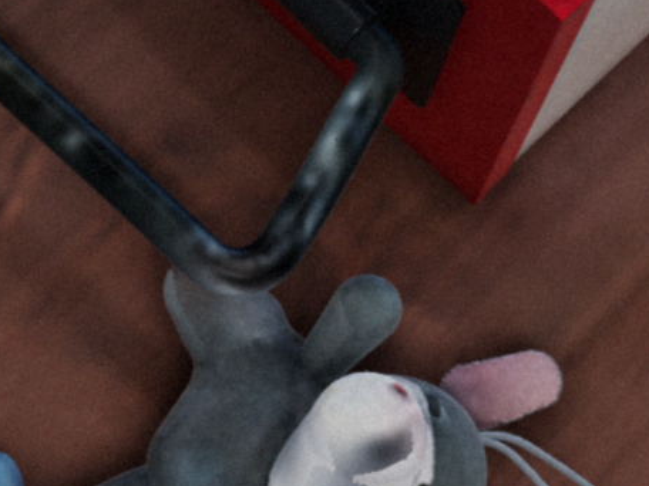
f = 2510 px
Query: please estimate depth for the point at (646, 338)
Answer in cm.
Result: 46.5 centimeters
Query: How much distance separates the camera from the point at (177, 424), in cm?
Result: 43.1 centimeters
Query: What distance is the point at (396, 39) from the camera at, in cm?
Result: 43.6 centimeters
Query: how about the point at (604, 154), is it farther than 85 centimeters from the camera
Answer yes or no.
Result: No
